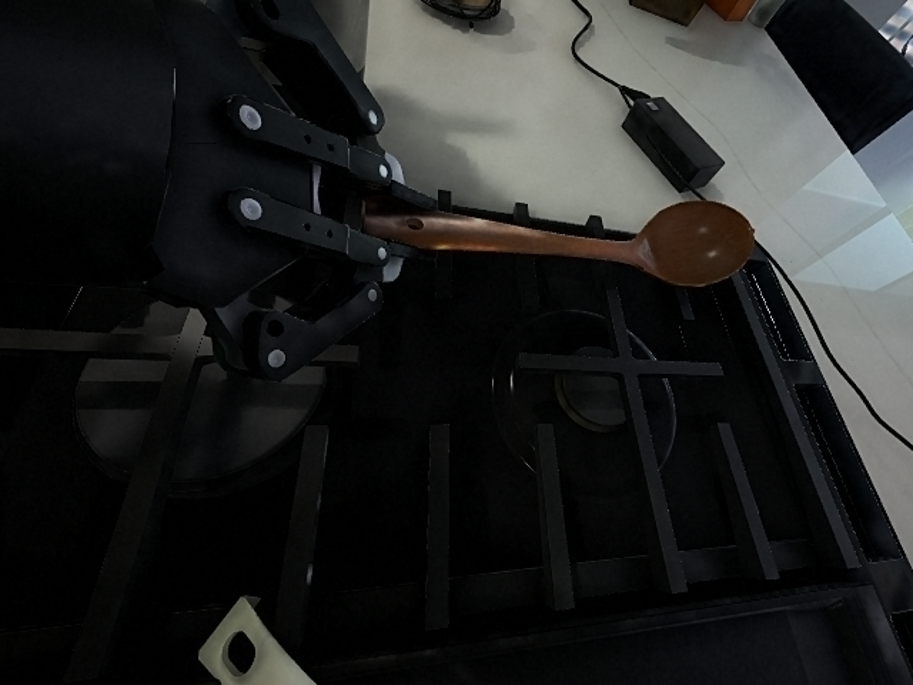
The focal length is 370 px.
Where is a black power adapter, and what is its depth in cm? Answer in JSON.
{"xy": [661, 126], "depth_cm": 39.0}
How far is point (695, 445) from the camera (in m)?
0.286
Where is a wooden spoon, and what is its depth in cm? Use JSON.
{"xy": [696, 227], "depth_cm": 28.1}
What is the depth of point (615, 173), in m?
0.386
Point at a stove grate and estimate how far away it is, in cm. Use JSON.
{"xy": [554, 581], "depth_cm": 17.4}
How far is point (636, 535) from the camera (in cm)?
24.4
